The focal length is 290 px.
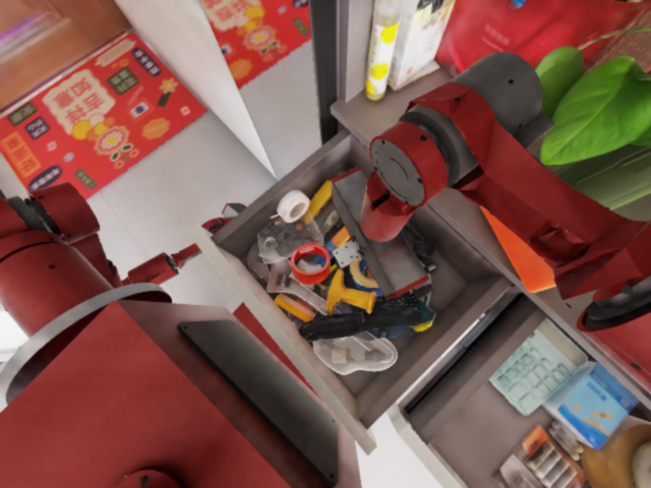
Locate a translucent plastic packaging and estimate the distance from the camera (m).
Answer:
(335,357), 0.458 m

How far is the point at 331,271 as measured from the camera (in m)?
0.50

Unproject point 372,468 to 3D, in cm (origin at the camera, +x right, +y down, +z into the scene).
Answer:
(19.3, 91.6, 117.8)

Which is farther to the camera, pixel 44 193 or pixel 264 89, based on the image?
pixel 264 89

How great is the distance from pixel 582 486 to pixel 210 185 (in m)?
1.61

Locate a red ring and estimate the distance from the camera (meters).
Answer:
[296,255], 0.515 meters

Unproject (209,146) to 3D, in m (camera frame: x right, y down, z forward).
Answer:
(-0.630, -0.526, 1.561)

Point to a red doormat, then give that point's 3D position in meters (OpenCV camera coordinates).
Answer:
(122, 130), at (-1.124, -0.628, 1.598)

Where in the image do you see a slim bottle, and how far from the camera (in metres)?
(378, 38), 0.358 metres

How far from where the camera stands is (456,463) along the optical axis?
0.45 metres

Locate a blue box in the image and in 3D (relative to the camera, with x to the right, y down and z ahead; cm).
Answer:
[596, 420], at (39.7, 25.9, 42.3)

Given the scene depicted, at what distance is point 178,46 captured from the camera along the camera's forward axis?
1144 millimetres

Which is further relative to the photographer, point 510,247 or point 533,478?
point 533,478

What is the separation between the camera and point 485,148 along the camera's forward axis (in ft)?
0.58

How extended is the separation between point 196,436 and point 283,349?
0.17 m

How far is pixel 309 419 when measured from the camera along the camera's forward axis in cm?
35.9

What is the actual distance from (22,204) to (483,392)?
2.391 ft

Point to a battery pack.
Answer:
[543,468]

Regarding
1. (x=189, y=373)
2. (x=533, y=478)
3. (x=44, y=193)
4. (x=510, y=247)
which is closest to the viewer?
(x=189, y=373)

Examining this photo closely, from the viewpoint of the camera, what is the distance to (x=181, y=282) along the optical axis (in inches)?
54.73

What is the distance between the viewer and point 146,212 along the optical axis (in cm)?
148.2

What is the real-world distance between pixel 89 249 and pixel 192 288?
0.95 meters

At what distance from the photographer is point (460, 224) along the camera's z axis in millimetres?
408
